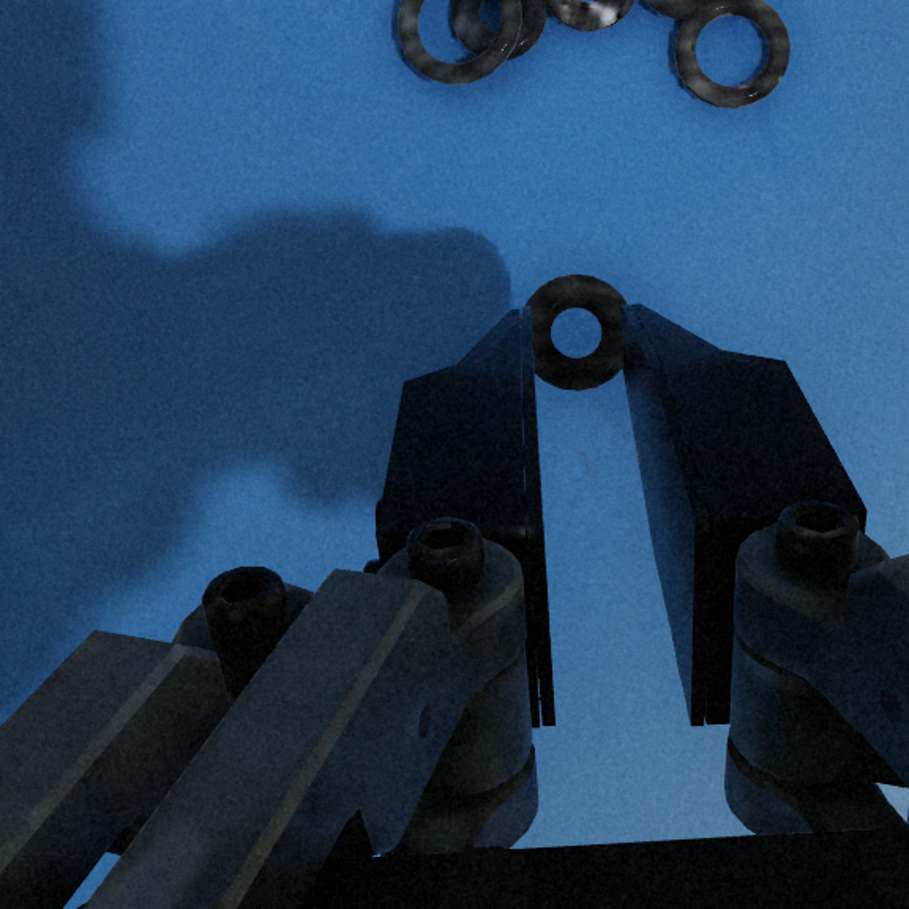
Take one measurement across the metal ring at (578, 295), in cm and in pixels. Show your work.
Real span ≈ 1.5 cm
Opposite edges: (576, 274), (576, 390)
Apparent span = 390 - 274 = 116 px
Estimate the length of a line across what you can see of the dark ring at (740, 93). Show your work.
Real span ≈ 1.7 cm
Opposite edges: (673, 54), (790, 54)
Apparent span = 790 - 673 = 117 px
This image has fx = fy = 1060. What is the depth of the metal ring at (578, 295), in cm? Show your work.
Distance = focal length * real span / apparent span = 1060 * 1.5 / 116 = 13.7 cm
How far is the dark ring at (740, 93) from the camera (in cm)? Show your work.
Distance = focal length * real span / apparent span = 1060 * 1.7 / 117 = 15.4 cm
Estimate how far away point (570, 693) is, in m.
0.163
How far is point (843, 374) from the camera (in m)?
0.162
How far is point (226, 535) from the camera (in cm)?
16.6
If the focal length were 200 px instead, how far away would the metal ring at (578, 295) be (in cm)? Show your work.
Distance = focal length * real span / apparent span = 200 * 1.5 / 116 = 2.6 cm
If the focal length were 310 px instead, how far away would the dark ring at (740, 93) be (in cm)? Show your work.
Distance = focal length * real span / apparent span = 310 * 1.7 / 117 = 4.5 cm
